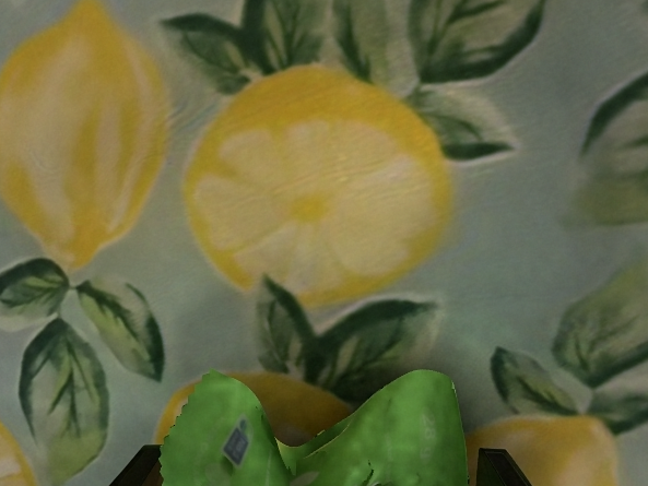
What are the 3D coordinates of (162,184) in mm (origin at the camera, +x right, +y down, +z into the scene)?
(-53, -20, 125)

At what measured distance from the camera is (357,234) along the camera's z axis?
0.381ft

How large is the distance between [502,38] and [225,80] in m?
0.083

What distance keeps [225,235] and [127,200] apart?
3.6 centimetres

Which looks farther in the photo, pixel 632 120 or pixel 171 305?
pixel 171 305

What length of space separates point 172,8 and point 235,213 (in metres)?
0.068

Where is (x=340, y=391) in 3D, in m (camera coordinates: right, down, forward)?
(0.005, 0.048, 0.121)

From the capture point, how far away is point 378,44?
11.0 centimetres

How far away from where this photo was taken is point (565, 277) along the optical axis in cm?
10.7

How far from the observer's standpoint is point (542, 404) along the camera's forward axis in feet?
0.368

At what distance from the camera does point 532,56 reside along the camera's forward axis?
10.5 centimetres

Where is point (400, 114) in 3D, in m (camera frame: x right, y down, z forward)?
(0.023, -0.038, 0.111)

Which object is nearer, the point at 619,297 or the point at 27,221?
the point at 619,297

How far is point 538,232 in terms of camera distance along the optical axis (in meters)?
0.107

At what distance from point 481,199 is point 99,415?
14.8 centimetres

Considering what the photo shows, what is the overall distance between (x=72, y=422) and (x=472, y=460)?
138mm

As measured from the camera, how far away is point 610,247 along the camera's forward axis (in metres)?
0.105

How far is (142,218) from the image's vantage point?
0.417 feet

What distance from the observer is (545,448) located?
4.45 inches
